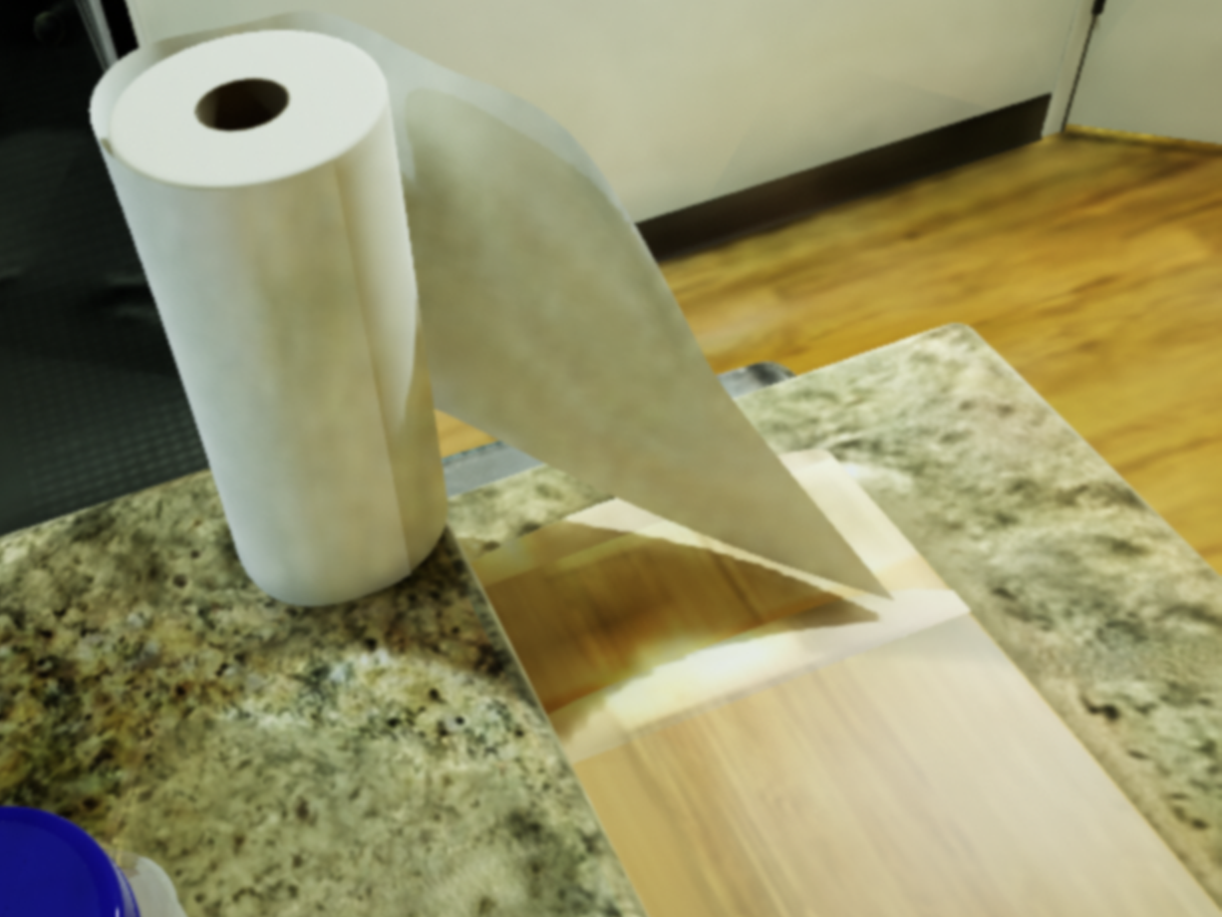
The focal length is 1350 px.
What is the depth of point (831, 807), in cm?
75.5
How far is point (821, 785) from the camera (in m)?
0.765
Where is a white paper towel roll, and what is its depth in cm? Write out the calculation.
Pixel: (512, 261)
Edges: (227, 521), (642, 236)
Span in the image = √((642 - 227)² + (521 - 236)²) = 503 px
Physical span ≈ 26.6 cm
Depth = focal length × physical span / span in the image = 1350 × 26.6 / 503 = 71.4 cm
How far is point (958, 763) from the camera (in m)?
0.765
